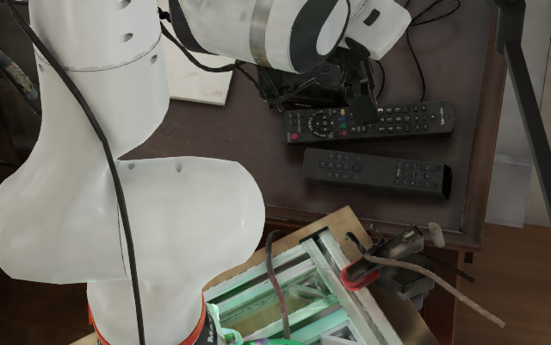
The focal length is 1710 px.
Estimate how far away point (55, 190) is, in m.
1.501
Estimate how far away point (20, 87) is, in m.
1.598
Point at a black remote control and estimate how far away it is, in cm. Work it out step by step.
Position in the image: (315, 128)
Edges: (283, 129), (453, 118)
Size in the image = √((453 − 283)² + (129 − 118)²) = 170 px
Physical size ≈ 21.2 cm
Distance from the camera = focal length × physical size ÷ size in the image = 1710 × 21.2 ÷ 170 = 213.2 cm
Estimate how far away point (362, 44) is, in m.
1.868
